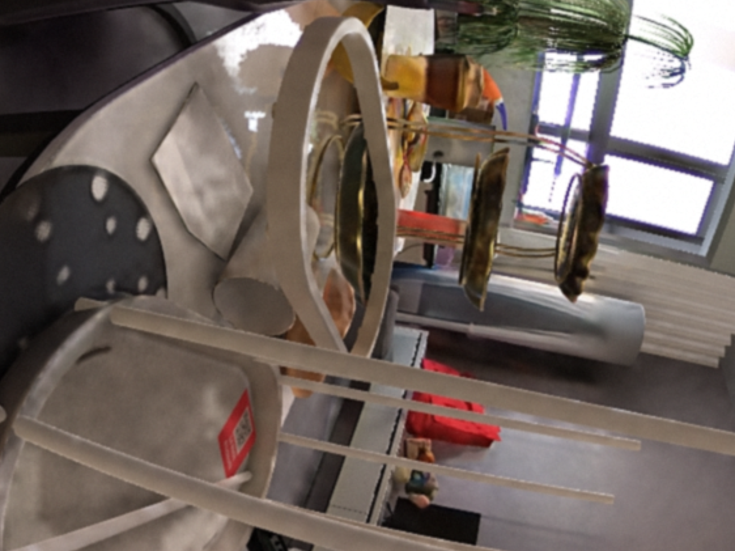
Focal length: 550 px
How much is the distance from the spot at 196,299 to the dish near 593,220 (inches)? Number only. 18.6
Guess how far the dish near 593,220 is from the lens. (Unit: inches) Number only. 25.0
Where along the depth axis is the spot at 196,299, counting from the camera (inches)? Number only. 16.4
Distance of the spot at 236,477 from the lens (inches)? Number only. 20.5
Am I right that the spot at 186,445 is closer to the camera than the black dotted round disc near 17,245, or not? No.
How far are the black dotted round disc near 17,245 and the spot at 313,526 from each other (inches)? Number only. 7.2
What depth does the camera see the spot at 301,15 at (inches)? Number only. 21.3
